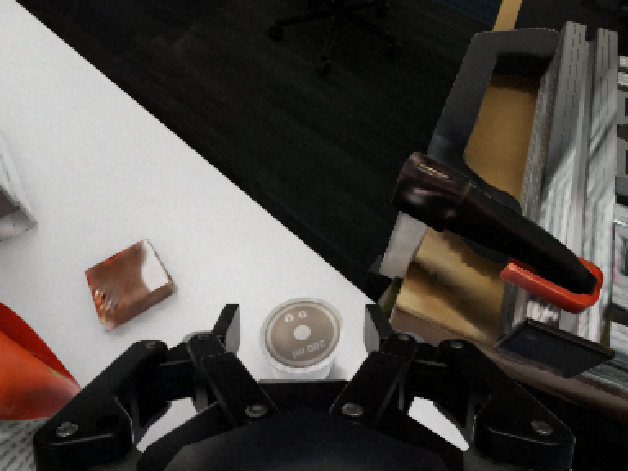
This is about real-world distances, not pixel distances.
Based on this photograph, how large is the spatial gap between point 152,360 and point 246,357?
0.119 metres

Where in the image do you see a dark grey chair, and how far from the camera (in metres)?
[393, 53], 1.688 metres

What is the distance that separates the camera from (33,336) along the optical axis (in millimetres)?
223

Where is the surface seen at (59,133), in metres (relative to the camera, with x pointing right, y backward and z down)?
(-0.231, -0.365, -0.093)

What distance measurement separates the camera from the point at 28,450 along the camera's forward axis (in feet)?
0.535

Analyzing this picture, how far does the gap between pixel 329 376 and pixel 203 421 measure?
0.149 m

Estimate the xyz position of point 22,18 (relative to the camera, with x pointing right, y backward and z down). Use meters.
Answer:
(-0.341, -0.468, -0.253)

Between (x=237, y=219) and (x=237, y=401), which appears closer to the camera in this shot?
(x=237, y=401)

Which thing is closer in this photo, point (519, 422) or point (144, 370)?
point (519, 422)

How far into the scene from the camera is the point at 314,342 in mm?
216

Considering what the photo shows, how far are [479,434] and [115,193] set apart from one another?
0.311m

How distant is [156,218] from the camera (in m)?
0.315

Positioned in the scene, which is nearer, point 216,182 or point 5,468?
point 5,468

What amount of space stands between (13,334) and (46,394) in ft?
0.169

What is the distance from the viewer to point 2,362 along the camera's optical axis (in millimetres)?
193

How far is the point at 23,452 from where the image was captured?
0.536 ft

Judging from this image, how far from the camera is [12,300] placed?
274 millimetres

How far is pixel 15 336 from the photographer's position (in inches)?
8.69
